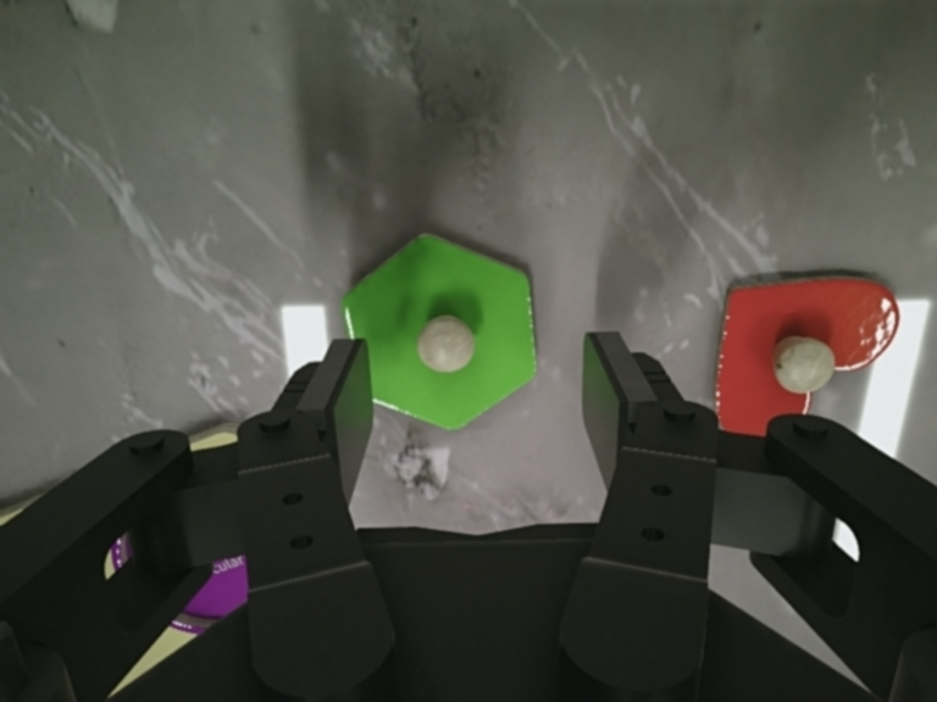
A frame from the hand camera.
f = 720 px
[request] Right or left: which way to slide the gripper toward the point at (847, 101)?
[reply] Right, that's it.
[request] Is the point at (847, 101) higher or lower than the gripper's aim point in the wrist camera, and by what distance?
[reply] About 5.7 cm up.
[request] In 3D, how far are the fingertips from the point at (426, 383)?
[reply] My estimate: 2.5 cm.
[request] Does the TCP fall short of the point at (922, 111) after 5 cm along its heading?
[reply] No.
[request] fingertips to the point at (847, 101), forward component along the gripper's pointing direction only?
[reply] Looks like 2.4 cm.
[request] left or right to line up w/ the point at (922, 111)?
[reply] Right, I think.
